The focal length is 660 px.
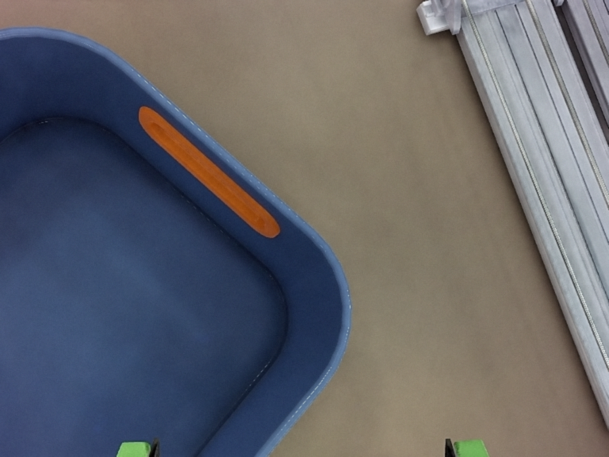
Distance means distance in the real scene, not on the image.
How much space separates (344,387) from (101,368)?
0.126 meters

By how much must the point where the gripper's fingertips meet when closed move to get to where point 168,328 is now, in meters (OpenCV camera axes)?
(-0.068, -0.006, 0.175)

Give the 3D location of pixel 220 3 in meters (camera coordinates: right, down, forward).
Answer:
(-0.047, -0.125, 0.371)

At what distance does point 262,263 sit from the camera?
0.348 meters

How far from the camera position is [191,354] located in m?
0.335

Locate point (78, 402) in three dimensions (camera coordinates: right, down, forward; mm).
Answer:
(-109, 84, 320)

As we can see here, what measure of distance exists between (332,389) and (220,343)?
0.066 meters

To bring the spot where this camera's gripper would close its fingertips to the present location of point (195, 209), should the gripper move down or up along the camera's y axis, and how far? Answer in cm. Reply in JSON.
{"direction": "up", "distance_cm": 6.6}

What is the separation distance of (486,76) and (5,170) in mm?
269

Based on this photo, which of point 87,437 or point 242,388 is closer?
point 87,437

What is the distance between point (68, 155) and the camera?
0.336 meters

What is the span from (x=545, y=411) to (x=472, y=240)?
10.6cm

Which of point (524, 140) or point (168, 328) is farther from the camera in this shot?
point (524, 140)

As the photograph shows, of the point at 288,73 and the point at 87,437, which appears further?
the point at 288,73

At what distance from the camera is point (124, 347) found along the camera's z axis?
328 millimetres

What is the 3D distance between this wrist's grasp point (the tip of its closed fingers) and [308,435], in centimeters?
19.6

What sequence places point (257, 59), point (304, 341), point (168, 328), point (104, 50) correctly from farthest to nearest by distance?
point (257, 59) > point (168, 328) > point (304, 341) > point (104, 50)

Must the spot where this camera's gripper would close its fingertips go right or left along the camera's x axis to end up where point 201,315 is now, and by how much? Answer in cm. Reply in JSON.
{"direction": "left", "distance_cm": 5.2}

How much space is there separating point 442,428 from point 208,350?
0.447ft

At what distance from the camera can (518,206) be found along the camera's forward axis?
394 millimetres

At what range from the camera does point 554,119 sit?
1.300 feet

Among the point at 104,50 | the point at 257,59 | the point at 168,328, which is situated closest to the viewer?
the point at 104,50

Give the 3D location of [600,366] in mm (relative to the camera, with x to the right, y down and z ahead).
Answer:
(169, 79, 380)

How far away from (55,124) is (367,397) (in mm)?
216

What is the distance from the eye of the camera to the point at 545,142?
1.292ft

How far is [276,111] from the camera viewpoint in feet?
1.212

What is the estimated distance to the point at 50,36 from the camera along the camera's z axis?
26.2cm
